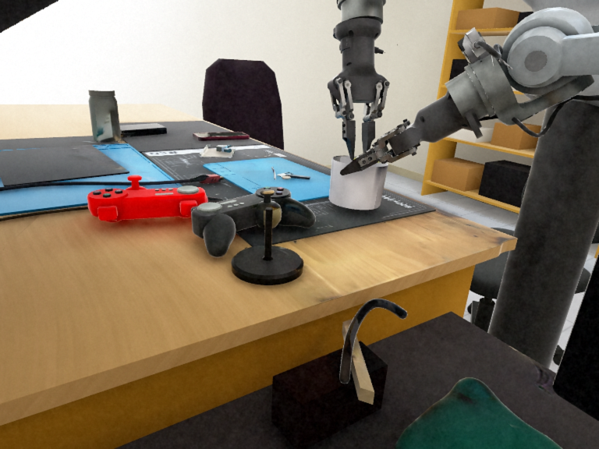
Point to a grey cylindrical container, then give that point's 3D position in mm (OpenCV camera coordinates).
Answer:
[99, 104], at (-497, -299, 1017)

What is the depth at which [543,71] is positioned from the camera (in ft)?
1.48

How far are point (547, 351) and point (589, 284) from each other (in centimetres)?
76.1

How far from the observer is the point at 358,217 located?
629mm

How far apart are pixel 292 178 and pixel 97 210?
1.274 ft

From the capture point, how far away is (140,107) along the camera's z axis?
1.84 metres

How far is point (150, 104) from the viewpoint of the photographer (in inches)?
76.79

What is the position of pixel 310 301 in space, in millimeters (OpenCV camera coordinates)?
(10, 75, 402)

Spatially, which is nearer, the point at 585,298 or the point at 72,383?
the point at 585,298

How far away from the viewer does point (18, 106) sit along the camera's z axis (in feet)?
5.43

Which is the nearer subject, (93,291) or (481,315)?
(93,291)

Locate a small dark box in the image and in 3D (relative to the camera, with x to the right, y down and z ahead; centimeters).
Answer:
[324, 408], at (2.1, 15.3, 34.2)

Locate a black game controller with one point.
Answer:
(213, 223)

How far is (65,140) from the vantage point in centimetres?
105.3

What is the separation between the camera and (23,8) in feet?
2.03

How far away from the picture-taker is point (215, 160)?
93.6cm

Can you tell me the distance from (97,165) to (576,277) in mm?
952

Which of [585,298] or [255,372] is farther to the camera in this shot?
[255,372]

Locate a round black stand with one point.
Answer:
(287, 270)

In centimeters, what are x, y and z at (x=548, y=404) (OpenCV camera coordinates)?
(24.9, 18.0, 40.9)

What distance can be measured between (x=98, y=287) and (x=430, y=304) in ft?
1.30
